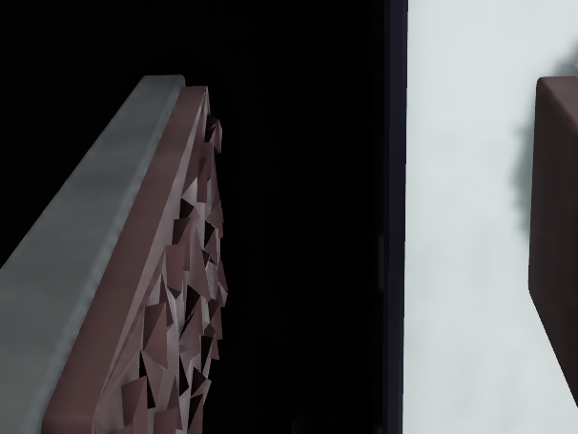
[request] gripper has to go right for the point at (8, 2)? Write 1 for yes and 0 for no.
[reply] 0
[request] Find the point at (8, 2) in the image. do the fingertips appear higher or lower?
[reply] lower
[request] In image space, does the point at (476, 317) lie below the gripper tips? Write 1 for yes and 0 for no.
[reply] 1
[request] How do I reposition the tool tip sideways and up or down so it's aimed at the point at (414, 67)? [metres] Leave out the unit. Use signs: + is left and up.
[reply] -0.004, +0.007
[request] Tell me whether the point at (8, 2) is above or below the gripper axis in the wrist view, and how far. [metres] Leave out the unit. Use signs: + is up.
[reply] +0.013
